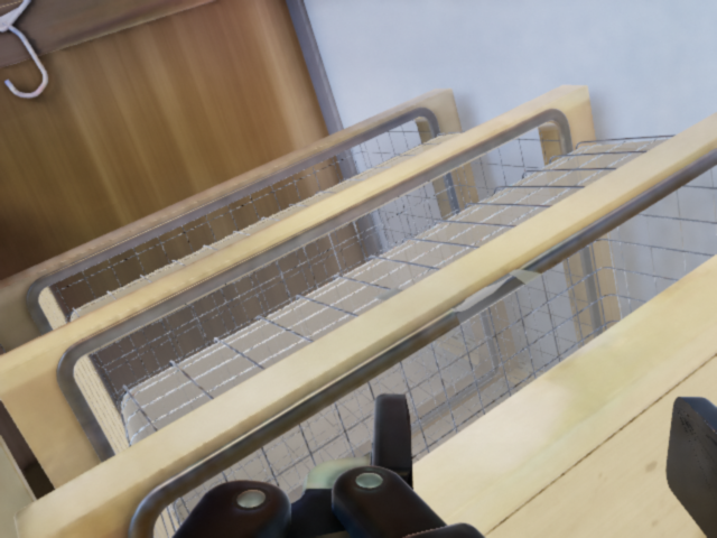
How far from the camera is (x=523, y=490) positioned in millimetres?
256

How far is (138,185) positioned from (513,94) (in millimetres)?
641

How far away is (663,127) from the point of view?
714 mm

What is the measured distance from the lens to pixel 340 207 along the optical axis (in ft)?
1.954

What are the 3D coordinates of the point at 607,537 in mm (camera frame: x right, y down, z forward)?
(103, 111, 289)

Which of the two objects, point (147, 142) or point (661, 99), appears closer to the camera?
point (661, 99)

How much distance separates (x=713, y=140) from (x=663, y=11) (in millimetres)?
240

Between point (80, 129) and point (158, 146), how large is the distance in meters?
0.126

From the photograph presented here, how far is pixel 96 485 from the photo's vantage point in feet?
1.057

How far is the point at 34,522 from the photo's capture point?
0.311 m

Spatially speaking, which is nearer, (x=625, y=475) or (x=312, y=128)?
(x=625, y=475)

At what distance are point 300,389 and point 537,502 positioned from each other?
133mm

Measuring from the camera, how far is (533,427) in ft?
0.879

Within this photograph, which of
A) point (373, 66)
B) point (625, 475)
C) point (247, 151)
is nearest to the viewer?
point (625, 475)

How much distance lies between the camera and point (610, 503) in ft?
0.935

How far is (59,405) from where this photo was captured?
1.679ft

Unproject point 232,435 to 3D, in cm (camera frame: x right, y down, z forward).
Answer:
(-6.0, 8.0, 33.5)
